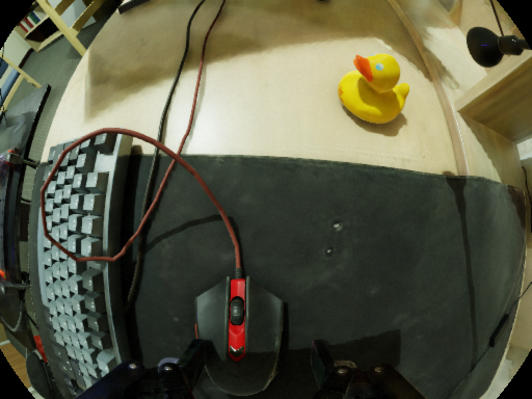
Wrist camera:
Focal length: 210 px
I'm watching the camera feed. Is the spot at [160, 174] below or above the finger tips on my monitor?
Above.
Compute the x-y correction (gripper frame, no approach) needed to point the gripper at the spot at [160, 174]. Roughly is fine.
4 in left, 5 in up.
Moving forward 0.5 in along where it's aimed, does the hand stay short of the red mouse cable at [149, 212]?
Yep.
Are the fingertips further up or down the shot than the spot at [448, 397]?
Up.
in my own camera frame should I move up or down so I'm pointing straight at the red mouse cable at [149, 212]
Up.
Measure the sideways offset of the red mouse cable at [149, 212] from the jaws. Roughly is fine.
4 in left.
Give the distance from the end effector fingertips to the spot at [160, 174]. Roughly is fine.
6 in.
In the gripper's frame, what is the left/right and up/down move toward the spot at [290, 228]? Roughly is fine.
1 in right, 3 in up.
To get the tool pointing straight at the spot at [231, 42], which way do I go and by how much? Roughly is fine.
1 in left, 12 in up.
